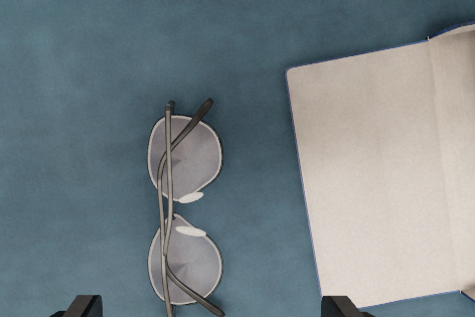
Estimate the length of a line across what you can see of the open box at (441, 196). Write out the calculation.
True size ≈ 15.6 cm
Opposite edges: (417, 41), (456, 291)
Size in the image = sqrt((456 - 417)^2 + (291 - 41)^2) = 253 px
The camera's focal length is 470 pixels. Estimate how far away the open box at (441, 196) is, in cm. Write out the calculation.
Distance from the camera = focal length * true size / size in the image = 470 * 15.6 / 253 = 29.0 cm
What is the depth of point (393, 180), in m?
0.287
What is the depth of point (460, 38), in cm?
27.6
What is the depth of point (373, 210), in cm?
28.9
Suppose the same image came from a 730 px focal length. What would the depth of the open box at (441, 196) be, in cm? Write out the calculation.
Distance from the camera = focal length * true size / size in the image = 730 * 15.6 / 253 = 45.0 cm
